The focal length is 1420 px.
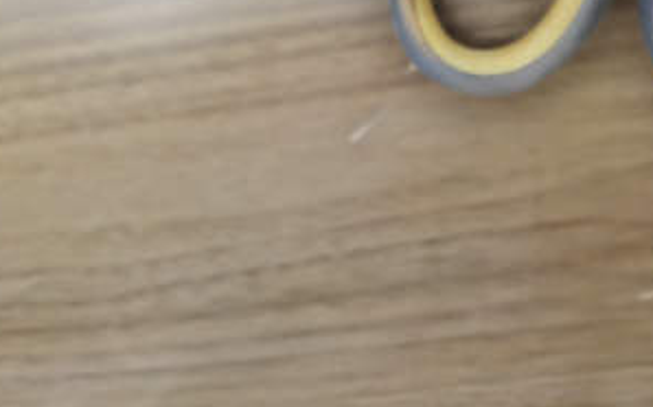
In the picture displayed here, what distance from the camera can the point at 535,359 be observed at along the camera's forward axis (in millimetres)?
295

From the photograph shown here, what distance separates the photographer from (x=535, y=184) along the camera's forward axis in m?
0.279

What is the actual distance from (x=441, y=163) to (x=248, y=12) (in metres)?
0.048

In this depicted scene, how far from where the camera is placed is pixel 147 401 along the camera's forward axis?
0.299 m

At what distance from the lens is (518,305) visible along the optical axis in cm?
29.0

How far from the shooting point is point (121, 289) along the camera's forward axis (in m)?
0.288

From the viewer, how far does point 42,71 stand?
0.270m

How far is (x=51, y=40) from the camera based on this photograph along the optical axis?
0.876 feet

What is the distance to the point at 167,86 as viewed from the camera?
0.271m

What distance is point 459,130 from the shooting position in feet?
0.900

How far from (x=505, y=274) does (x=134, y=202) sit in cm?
7.5

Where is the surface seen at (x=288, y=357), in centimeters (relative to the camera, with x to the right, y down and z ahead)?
(-0.8, 3.2, 29.5)

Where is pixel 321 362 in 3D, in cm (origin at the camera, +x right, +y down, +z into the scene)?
(-0.1, 3.3, 29.5)

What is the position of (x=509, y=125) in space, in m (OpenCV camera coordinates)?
(0.036, -0.015, 0.274)
